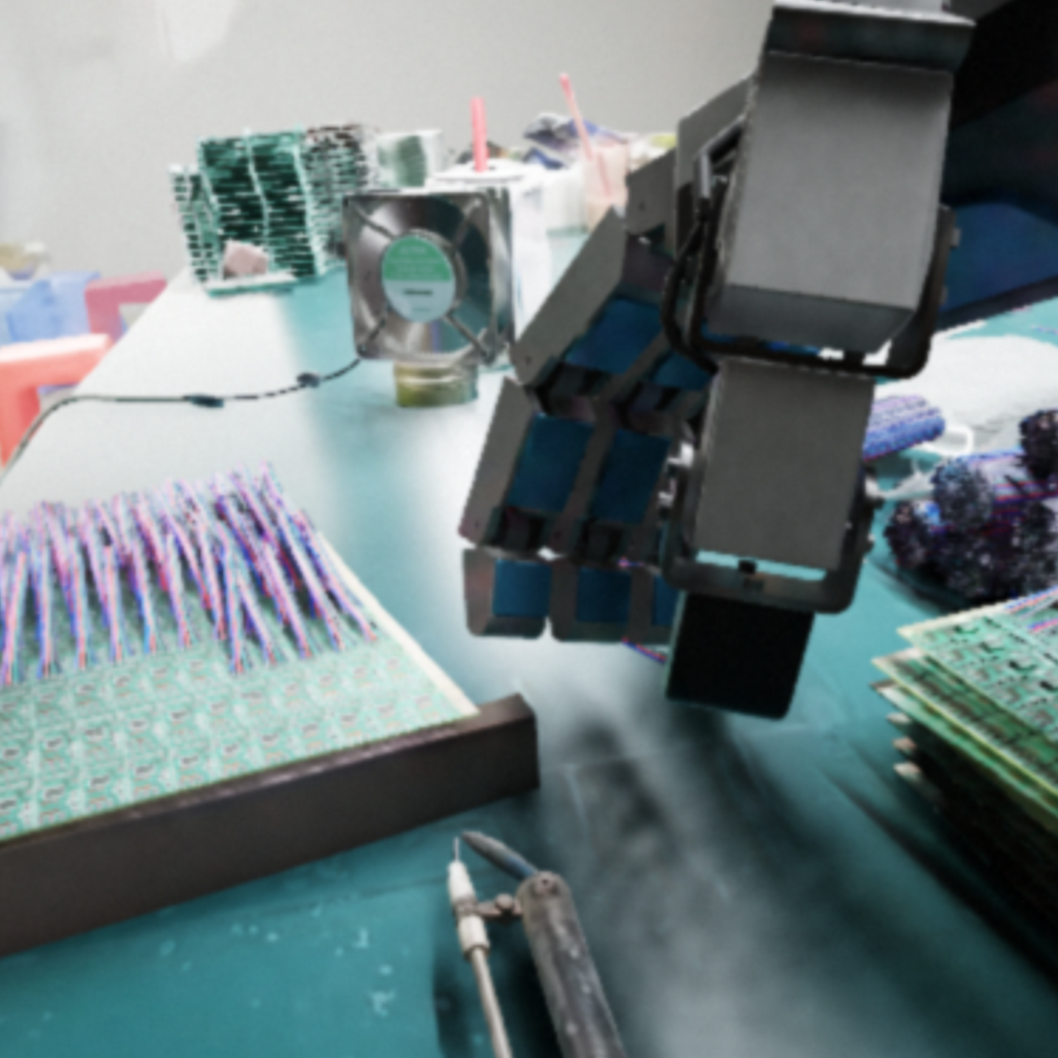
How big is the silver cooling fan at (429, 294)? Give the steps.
Physical size ≈ 12.2 cm
Edge pixels: (426, 189), (432, 362)
Size in pixels = √((432 - 426)² + (362 - 189)²) = 173 px
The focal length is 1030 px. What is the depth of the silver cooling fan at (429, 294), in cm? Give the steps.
Depth = focal length × physical size / size in pixels = 1030 × 12.2 / 173 = 72.6 cm
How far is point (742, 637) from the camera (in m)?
0.192
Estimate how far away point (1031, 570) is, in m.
0.380
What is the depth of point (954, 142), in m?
0.201
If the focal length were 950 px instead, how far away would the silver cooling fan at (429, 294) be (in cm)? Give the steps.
Depth = focal length × physical size / size in pixels = 950 × 12.2 / 173 = 67.0 cm
